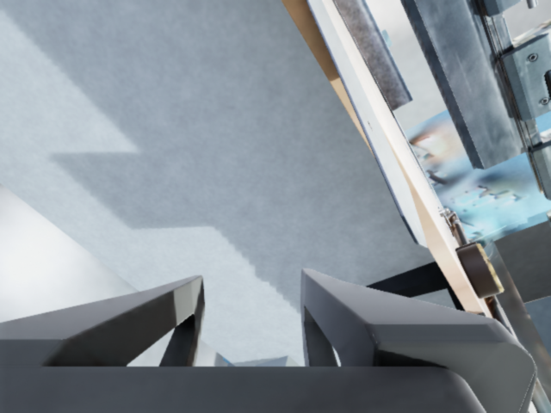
From the tips of the fingers, how far is it to point [301, 13]?
(a) 22 centimeters (b) 36 centimeters
Answer: a
How far must the jaws travel forward to reach the level of point [310, 45]?
(a) 19 centimeters (b) 4 centimeters (c) 2 centimeters (d) 9 centimeters
Answer: a
You're trying to reach point [310, 45]. Move left or right?
(a) left (b) right
Answer: b
Robot self-check: advance 10 centimeters in gripper direction; still short of point [469, 274]?
(a) Yes (b) No
Answer: a
how far left-right is point [469, 274] relative to the hand
(a) left: 24 centimeters (b) right: 24 centimeters
Answer: b
Up-down offset from the TCP line to point [310, 45], per the wrist camera?
(a) down: 10 centimeters (b) up: 10 centimeters
Answer: b
